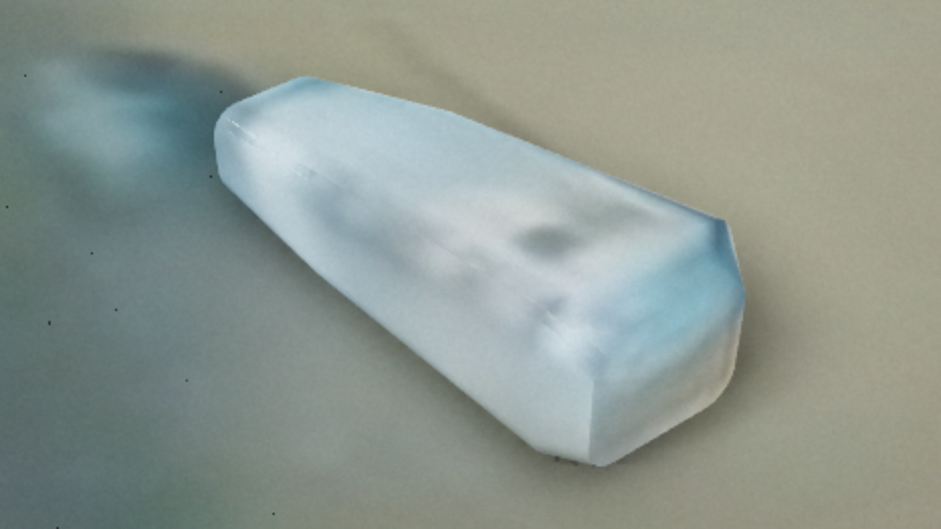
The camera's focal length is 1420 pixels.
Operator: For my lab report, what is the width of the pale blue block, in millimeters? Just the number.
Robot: 27
